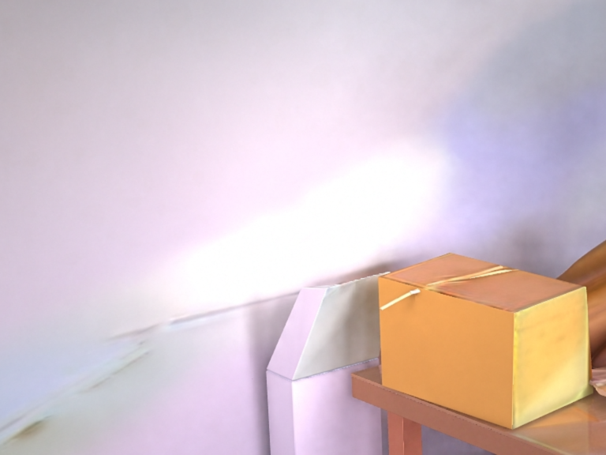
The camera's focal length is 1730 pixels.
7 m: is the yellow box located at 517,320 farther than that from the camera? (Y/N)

N

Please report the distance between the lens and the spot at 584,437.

around 3.28 m

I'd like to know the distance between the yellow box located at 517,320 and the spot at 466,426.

around 0.27 m

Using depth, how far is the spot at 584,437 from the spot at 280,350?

around 0.70 m

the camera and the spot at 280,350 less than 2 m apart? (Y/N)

N

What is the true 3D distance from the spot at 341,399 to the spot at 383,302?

around 0.28 m

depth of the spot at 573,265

around 3.68 m

